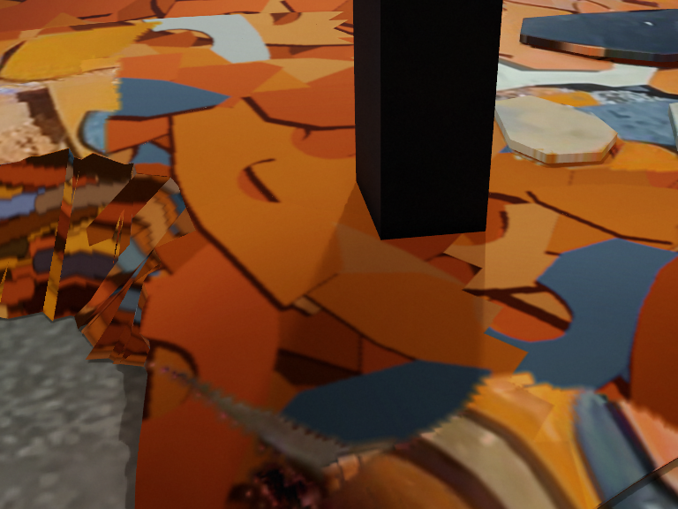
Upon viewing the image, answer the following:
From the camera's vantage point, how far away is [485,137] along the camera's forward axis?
0.347 m

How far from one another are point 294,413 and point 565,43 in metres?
0.327

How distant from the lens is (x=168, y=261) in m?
0.348

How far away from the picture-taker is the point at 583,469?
0.285 metres

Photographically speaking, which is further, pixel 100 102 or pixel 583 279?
pixel 100 102

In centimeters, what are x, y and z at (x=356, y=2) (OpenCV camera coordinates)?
(0.7, -9.7, 34.8)

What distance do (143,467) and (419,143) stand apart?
155 mm

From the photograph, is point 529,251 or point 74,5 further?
point 74,5

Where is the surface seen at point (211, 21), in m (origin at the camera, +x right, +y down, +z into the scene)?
(-0.074, -0.135, 0.524)

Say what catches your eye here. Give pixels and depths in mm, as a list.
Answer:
- long dark offcut (651, 26): 552 mm
- round beige offcut (541, 138): 429 mm

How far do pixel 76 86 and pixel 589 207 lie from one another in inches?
10.15

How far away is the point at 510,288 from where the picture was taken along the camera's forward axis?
0.341 m

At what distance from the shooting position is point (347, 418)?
28.6 centimetres

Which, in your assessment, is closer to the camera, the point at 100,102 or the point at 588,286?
the point at 588,286

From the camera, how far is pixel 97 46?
0.495 metres

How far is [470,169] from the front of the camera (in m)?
0.354

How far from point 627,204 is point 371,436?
18.0 cm

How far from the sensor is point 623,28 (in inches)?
21.51
